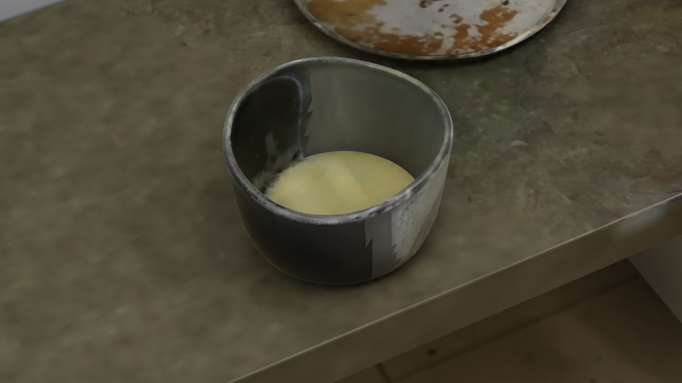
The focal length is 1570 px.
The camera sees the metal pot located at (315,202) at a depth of 1.61 meters.
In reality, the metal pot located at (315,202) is 0.21 meters wide.
